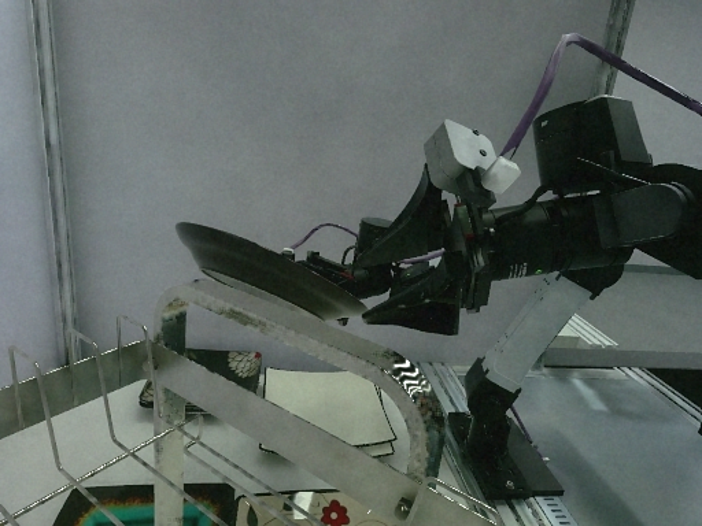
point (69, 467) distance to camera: 67.3 cm.
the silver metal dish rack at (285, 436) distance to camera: 25.5 cm.
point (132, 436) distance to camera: 74.8 cm.
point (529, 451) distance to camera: 79.4 cm.
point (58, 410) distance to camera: 27.4 cm.
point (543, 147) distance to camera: 35.9 cm.
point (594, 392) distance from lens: 102.7 cm.
